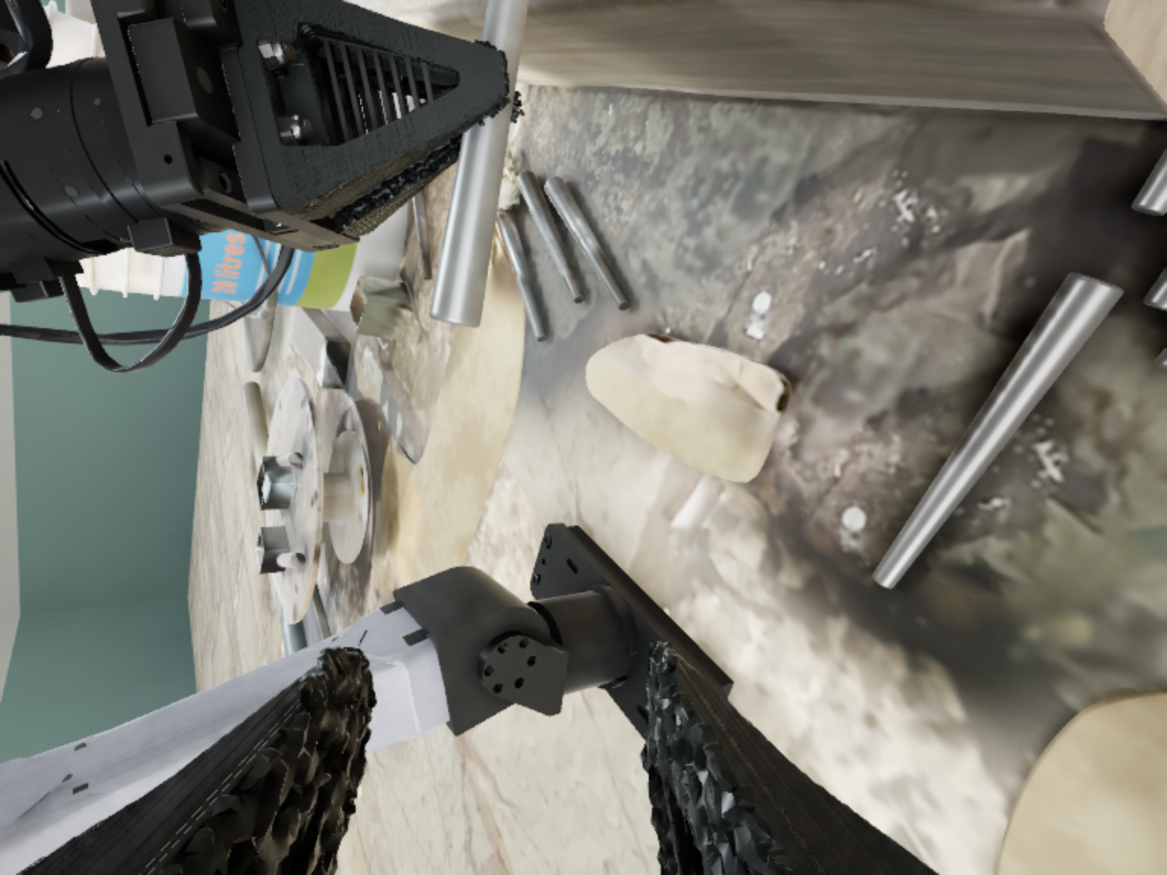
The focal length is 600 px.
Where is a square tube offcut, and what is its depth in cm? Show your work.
Location: (382, 298)
Edge pixels: (376, 337), (386, 279)
Apparent size = √((386 - 376)² + (337 - 279)²) = 59 px
Real size ≈ 7.9 cm
Distance from the camera = focal length · real size / apparent size = 600 · 7.9 / 59 = 80.3 cm
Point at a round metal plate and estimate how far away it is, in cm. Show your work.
Location: (280, 541)
Edge pixels: (258, 499), (370, 502)
Apparent size = √((370 - 258)² + (502 - 499)²) = 112 px
Real size ≈ 16.5 cm
Distance from the camera = focal length · real size / apparent size = 600 · 16.5 / 112 = 88.4 cm
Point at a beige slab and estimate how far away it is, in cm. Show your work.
Location: (655, 374)
Edge pixels: (661, 449), (703, 345)
Apparent size = √((703 - 661)² + (449 - 345)²) = 112 px
Real size ≈ 7.3 cm
Distance from the camera = focal length · real size / apparent size = 600 · 7.3 / 112 = 39.1 cm
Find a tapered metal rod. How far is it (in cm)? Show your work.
Location: (477, 183)
Edge pixels: (458, 158), (504, 164)
Apparent size = √((504 - 458)² + (164 - 158)²) = 46 px
Real size ≈ 1.5 cm
Distance from the camera = focal length · real size / apparent size = 600 · 1.5 / 46 = 19.6 cm
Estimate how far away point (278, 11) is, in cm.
17.6
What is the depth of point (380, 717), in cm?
30.5
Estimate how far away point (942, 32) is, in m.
0.18
